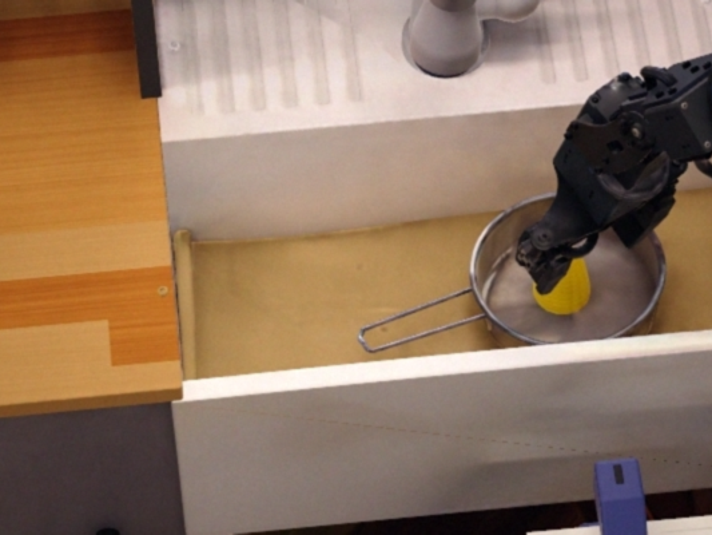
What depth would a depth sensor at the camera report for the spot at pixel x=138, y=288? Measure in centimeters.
The spot at pixel x=138, y=288 sits about 175 centimeters away.

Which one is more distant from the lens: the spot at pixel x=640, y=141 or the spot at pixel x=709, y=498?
the spot at pixel x=709, y=498

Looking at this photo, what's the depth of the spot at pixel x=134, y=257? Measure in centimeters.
The depth is 176 centimeters.

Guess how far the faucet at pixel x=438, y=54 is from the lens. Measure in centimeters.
That's 164 centimeters.

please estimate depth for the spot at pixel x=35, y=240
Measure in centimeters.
Its depth is about 177 centimeters.

